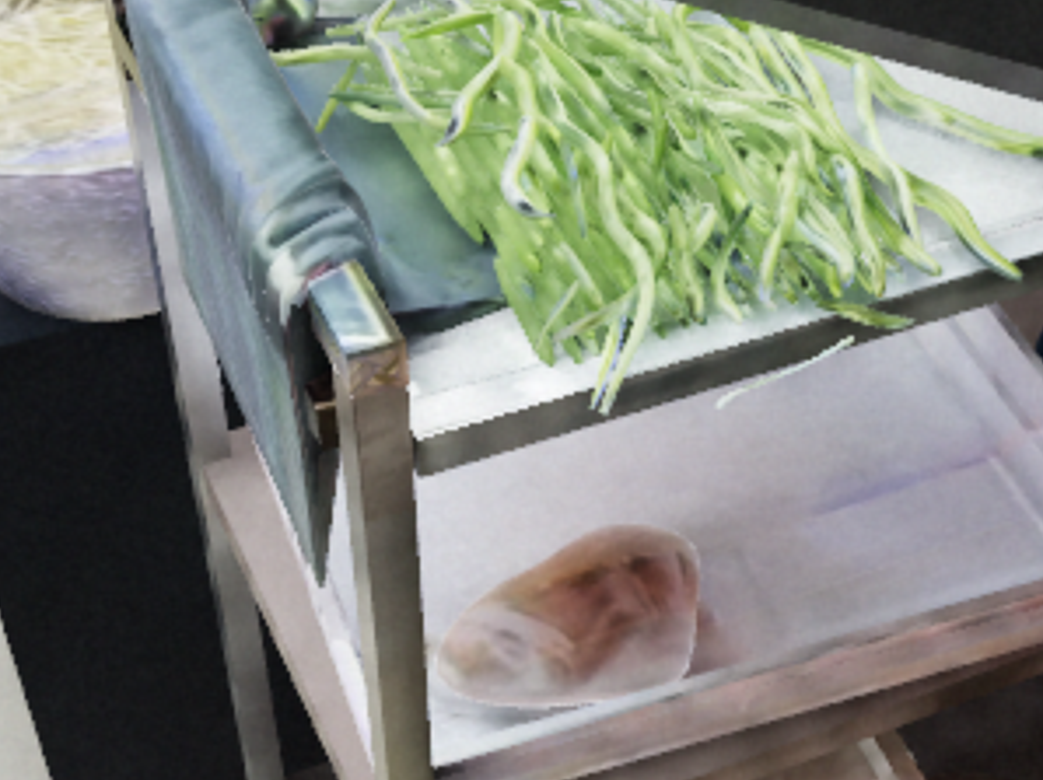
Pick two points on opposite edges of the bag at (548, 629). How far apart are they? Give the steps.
Actual span ≈ 16.6 cm
Edges: (437, 661), (699, 586)
Span in pixels = √((699 - 437)² + (661 - 586)²) = 273 px
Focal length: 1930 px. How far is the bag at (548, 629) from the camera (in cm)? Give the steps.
Depth = focal length × actual span / span in pixels = 1930 × 16.6 / 273 = 117.4 cm
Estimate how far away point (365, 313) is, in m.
0.790
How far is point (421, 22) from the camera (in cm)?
96.2
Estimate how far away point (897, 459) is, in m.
1.295
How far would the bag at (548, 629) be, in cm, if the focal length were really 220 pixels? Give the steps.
Depth = focal length × actual span / span in pixels = 220 × 16.6 / 273 = 13.4 cm
